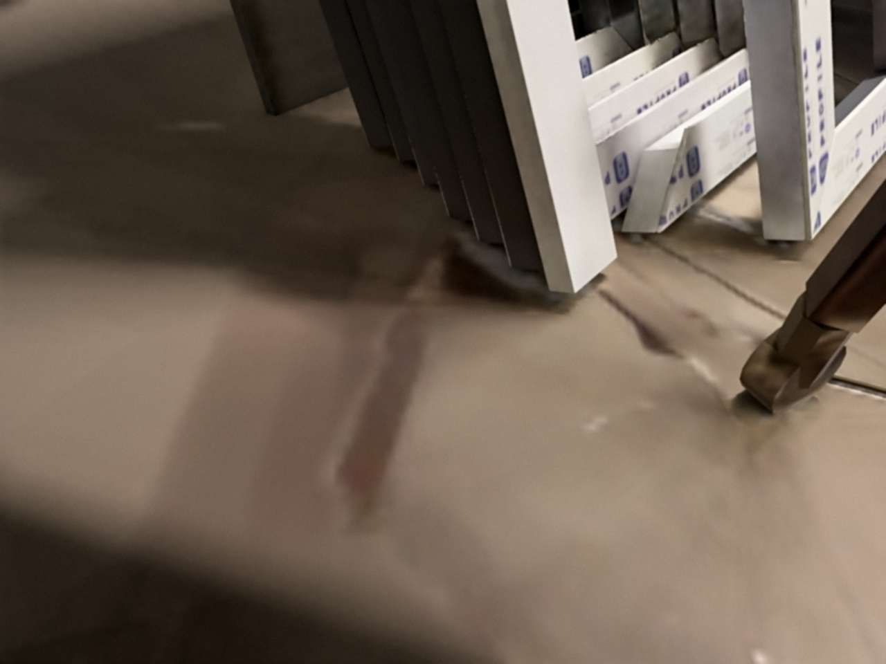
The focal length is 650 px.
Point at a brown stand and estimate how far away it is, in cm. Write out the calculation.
Position in the image: (855, 269)
Endpoints: (807, 279), (866, 323)
Apparent size = √((866 − 807)² + (323 − 279)²) = 74 px
Actual size ≈ 4.5 cm
Distance = focal length × actual size / apparent size = 650 × 4.5 / 74 = 39.5 cm
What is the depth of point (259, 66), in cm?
81.2
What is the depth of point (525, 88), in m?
0.48
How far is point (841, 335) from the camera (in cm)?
40.9
